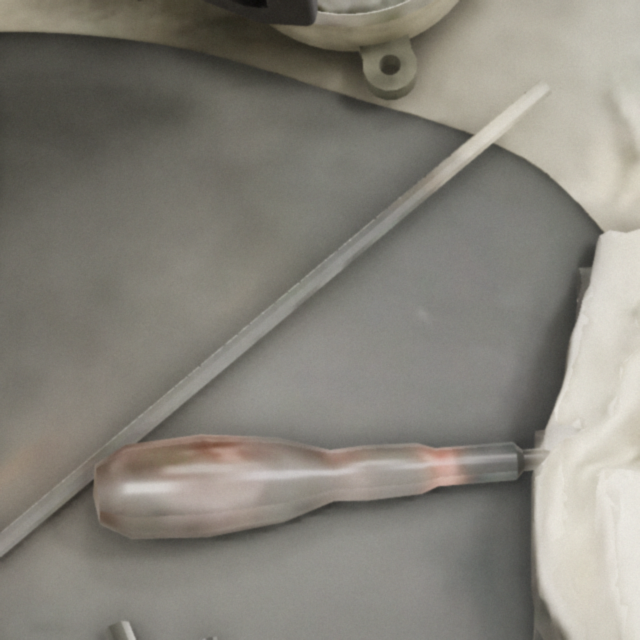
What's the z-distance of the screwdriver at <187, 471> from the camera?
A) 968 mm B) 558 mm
B

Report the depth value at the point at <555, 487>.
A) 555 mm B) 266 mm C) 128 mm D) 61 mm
A

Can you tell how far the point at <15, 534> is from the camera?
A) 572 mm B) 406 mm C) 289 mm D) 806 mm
A

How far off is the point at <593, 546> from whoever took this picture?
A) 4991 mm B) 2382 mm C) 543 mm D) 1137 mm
C

